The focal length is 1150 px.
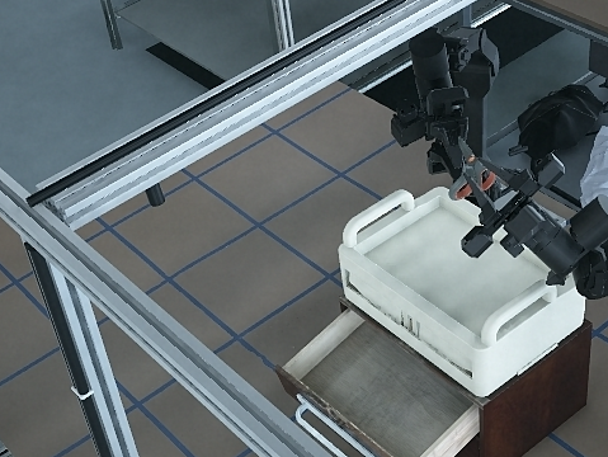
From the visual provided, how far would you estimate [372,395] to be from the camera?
6.359 feet

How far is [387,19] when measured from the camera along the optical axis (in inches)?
53.91

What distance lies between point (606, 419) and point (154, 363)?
848mm

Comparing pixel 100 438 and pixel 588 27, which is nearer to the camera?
pixel 100 438

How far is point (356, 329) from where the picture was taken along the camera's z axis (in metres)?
2.040

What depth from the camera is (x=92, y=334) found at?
1.257 m

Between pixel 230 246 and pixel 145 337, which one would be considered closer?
pixel 145 337

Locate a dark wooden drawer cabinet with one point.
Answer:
[527, 418]

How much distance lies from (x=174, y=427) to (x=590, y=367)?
76.6 cm

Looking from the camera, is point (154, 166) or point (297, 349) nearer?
point (154, 166)

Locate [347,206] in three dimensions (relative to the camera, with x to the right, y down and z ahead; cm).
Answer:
(9.4, -4.9, 251.3)

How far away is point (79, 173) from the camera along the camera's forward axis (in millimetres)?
1176

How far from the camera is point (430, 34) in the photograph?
1.817 m

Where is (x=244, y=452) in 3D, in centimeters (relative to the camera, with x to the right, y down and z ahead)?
(-10.6, 39.7, 202.4)

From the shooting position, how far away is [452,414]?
1.872 metres

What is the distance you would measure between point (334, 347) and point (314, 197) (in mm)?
596

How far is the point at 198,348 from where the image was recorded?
3.222ft

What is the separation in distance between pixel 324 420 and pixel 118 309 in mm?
928
